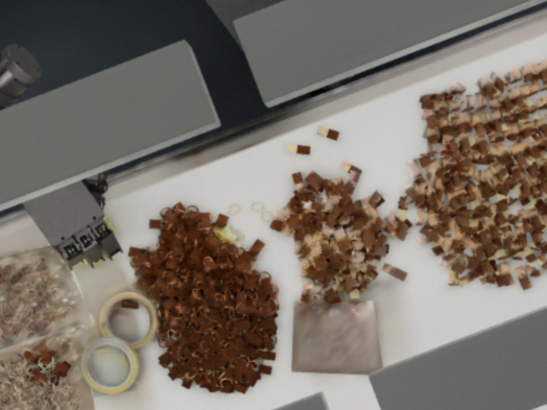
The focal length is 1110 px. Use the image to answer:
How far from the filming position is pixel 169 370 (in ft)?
6.295

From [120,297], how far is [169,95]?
1.081 metres

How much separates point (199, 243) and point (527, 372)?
44.11 inches

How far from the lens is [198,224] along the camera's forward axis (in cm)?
192.4

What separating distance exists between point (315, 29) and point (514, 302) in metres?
1.105

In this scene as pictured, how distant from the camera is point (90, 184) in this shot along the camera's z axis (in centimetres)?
181.8

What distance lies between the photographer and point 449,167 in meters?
1.876

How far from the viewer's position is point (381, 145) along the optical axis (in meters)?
1.912

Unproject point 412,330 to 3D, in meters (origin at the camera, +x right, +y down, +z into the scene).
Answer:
(0.239, 0.216, 1.886)

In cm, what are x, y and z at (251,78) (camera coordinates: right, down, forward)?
(-5.3, -30.3, 269.5)

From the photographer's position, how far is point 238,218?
1.930 meters

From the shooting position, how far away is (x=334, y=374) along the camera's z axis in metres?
1.895

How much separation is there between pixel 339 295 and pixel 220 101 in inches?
36.42

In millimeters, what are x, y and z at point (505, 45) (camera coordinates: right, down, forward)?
(401, -276, 1900)

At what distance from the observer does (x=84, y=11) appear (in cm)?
274.8

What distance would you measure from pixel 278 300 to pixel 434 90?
1.487 ft

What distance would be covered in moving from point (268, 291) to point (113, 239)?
27.8 centimetres

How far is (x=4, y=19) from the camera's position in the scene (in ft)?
9.078
